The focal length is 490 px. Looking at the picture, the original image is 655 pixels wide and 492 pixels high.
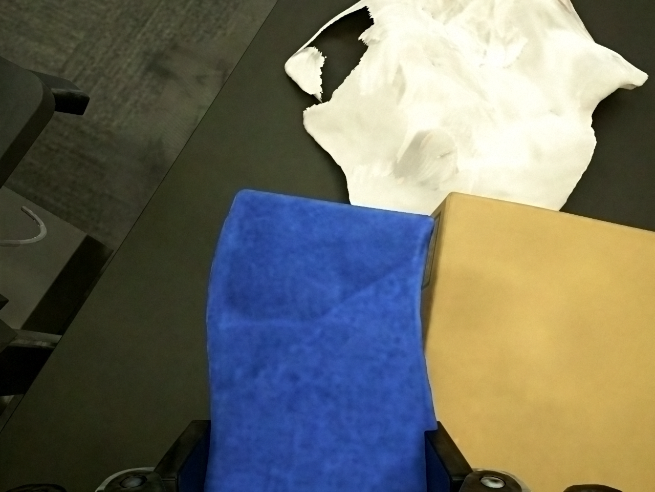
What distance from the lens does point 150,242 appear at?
0.492m

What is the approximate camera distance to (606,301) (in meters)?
0.221

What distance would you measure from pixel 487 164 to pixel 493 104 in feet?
0.202

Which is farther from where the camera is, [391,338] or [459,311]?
[459,311]

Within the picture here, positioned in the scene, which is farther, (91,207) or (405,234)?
(91,207)

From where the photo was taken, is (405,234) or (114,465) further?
(114,465)

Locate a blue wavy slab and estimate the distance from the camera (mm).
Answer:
(319,367), 146 mm

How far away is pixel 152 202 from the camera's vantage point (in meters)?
0.502

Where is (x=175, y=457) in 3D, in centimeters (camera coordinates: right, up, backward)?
(-3.8, -5.3, -12.3)

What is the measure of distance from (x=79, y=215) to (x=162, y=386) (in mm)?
947

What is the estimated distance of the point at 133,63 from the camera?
1.356 metres

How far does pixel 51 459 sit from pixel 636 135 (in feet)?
2.171

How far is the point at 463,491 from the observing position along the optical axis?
0.103 m

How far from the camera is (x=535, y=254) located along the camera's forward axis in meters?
0.225

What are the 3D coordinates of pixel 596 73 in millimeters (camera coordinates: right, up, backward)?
(258, 165, -474)

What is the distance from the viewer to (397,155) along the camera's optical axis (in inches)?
18.82

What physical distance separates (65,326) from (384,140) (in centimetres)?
102.5

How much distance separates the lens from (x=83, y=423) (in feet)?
1.476
